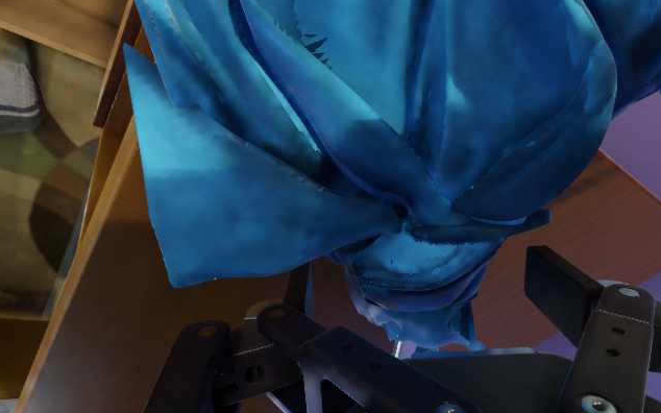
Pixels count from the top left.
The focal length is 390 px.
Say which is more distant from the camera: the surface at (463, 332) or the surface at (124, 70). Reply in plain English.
The surface at (124, 70), I'd say.
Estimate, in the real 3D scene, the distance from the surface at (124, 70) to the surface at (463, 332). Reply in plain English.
504 mm
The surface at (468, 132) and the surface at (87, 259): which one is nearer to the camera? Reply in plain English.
The surface at (468, 132) is closest.
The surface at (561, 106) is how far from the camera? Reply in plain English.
Maybe 69 mm.
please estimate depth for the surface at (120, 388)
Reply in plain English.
It's roughly 231 mm from the lens.
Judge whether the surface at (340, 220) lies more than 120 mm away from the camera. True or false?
False.
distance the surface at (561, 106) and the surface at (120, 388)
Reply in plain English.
Around 262 mm.
